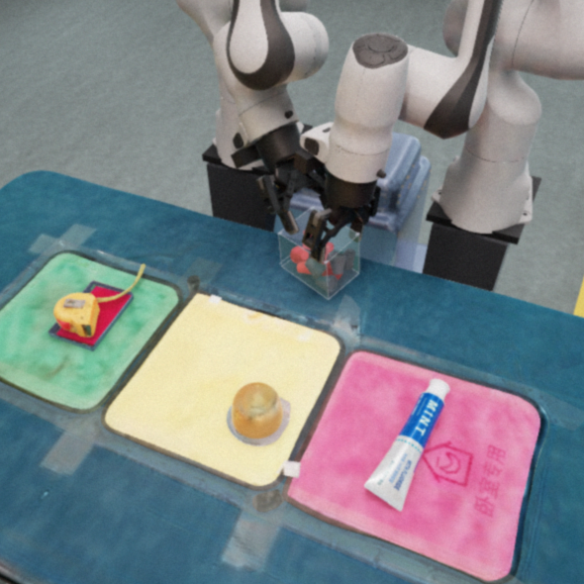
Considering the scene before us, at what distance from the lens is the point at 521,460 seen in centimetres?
82.1

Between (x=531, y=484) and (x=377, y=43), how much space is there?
1.945 feet

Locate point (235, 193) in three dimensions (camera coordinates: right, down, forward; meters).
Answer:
(-0.126, -0.216, 1.362)

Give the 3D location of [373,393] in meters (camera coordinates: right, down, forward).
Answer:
(0.120, 0.150, 0.906)

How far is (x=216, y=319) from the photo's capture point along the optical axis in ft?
3.321

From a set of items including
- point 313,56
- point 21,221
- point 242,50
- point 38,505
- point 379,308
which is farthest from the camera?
point 21,221

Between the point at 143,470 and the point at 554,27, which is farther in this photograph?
the point at 554,27

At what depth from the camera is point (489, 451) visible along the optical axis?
0.835m

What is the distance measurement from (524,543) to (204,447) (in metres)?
0.424

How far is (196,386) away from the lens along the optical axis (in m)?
0.915

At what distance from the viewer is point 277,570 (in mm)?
726

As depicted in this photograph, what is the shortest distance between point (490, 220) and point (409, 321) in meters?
0.275

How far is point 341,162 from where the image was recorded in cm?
86.6

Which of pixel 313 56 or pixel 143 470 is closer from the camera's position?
pixel 143 470

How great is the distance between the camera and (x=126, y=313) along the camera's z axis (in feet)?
3.356

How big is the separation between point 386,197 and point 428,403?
1.742 feet

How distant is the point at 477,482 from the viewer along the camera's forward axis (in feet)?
2.637
